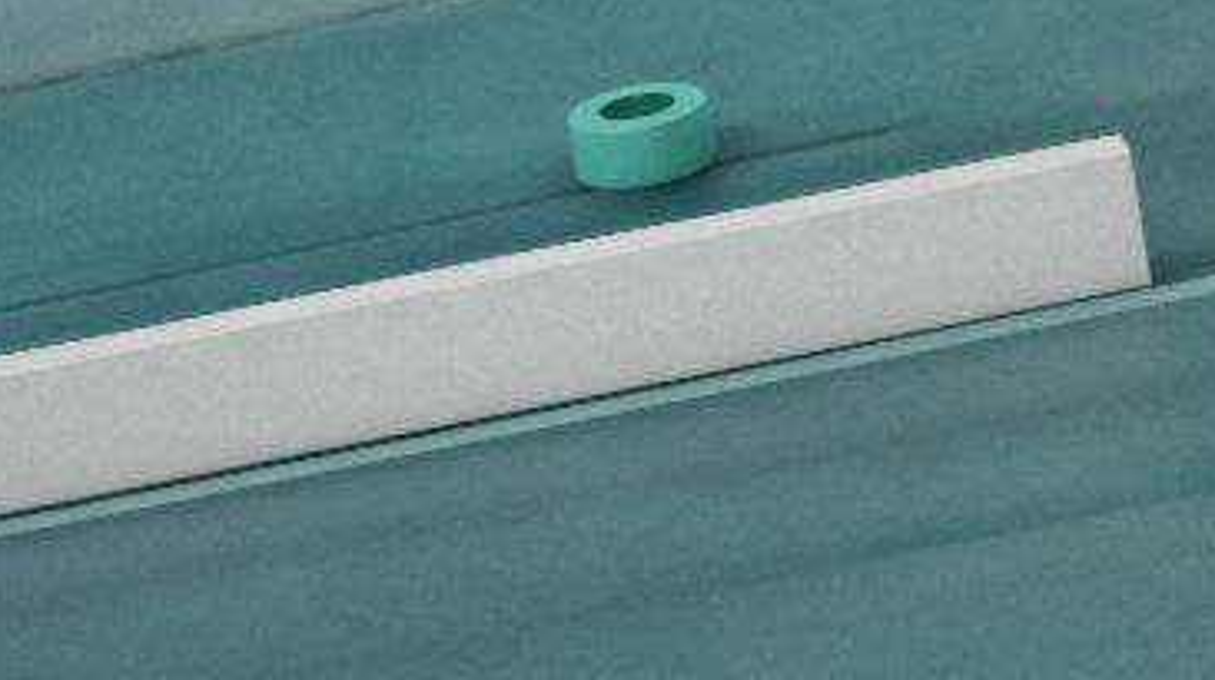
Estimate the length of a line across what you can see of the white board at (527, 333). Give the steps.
True span ≈ 4.3 cm
Edges: (512, 256), (542, 407)
Span in the image = √((542 - 512)² + (407 - 256)²) = 154 px
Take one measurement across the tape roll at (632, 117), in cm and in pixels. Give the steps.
True span ≈ 4.2 cm
Edges: (574, 148), (710, 123)
Span in the image = √((710 - 574)² + (148 - 123)²) = 138 px
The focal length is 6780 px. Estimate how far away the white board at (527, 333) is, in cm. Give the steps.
Depth = focal length × true span / span in the image = 6780 × 4.3 / 154 = 189.3 cm
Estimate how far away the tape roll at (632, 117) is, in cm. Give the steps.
Depth = focal length × true span / span in the image = 6780 × 4.2 / 138 = 206.3 cm
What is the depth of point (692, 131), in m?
2.049
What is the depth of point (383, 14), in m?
2.271
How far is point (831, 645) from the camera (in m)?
1.690
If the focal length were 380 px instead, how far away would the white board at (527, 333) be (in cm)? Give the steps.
Depth = focal length × true span / span in the image = 380 × 4.3 / 154 = 10.6 cm
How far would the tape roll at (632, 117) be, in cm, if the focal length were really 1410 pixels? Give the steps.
Depth = focal length × true span / span in the image = 1410 × 4.2 / 138 = 42.9 cm
